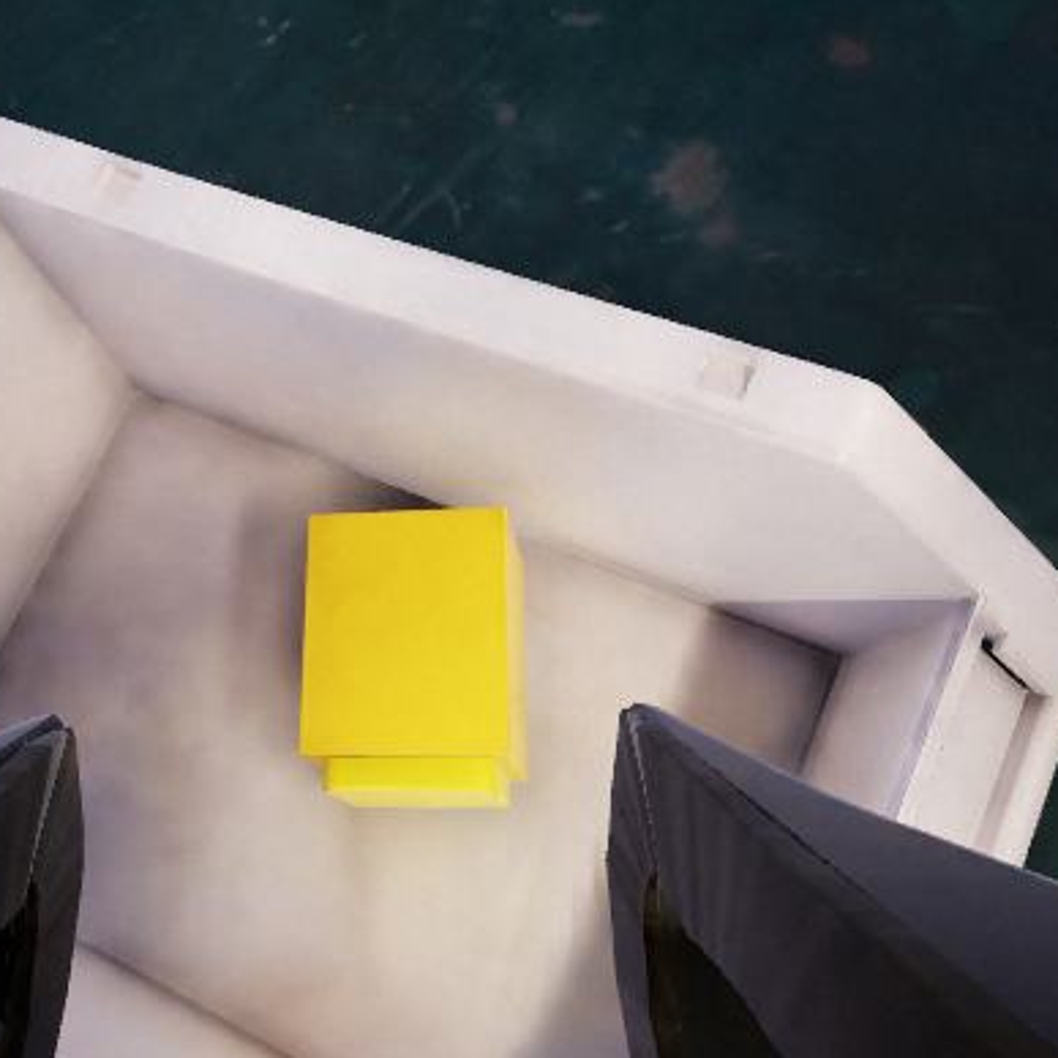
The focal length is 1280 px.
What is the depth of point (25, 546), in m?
0.242
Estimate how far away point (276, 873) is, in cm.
22.0
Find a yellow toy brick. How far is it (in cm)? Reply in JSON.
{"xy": [429, 614], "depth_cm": 19.8}
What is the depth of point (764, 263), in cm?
24.4
